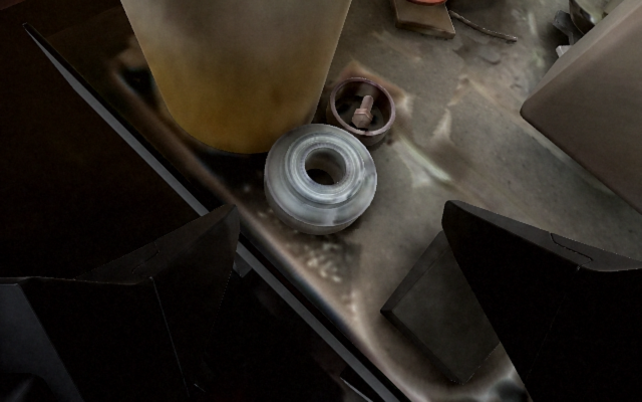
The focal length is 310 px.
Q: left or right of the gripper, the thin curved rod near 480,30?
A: right
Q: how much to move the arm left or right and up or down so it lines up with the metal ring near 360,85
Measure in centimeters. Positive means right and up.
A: 1.7, 3.7
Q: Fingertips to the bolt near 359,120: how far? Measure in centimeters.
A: 6.7
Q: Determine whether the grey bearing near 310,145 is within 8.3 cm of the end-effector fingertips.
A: yes
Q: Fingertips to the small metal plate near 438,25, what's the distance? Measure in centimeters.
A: 16.1
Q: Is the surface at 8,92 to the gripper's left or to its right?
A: left
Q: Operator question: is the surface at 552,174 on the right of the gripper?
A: yes
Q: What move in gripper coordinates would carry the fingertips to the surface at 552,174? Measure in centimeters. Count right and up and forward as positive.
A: 12.9, -1.0, 6.3
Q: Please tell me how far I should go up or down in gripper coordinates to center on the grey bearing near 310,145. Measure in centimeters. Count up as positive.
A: 1.8
